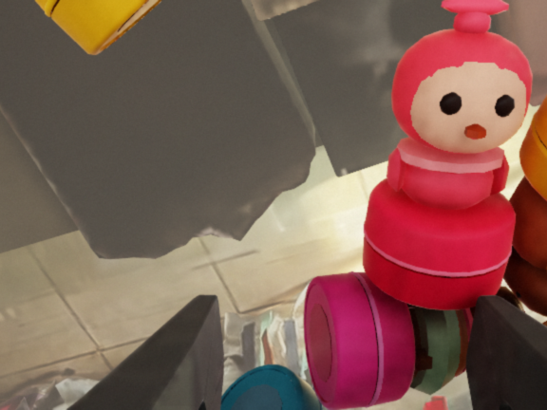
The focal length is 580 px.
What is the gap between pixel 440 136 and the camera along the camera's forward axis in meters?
0.074

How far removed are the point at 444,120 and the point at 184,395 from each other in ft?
0.148

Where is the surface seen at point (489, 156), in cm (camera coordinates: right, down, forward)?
(3.0, -0.7, 8.0)

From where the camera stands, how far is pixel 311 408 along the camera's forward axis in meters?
0.106

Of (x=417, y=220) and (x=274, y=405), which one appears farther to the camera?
(x=274, y=405)

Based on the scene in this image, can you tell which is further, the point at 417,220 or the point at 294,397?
the point at 294,397

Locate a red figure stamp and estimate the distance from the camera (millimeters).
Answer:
[430,225], 79 millimeters

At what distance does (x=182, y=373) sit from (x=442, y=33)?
0.174 ft

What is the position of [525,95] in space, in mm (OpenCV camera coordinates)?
(32, -14, 73)

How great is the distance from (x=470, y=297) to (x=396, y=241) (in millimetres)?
14

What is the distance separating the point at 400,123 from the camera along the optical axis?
0.262 feet

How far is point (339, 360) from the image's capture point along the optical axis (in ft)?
0.288

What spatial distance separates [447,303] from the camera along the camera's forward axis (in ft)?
0.270

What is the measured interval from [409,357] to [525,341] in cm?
2.8

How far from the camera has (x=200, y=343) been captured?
0.231ft

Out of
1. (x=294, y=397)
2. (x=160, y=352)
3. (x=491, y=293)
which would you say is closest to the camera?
(x=160, y=352)

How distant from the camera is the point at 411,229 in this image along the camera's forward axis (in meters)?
0.080

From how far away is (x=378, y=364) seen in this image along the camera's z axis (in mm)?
90
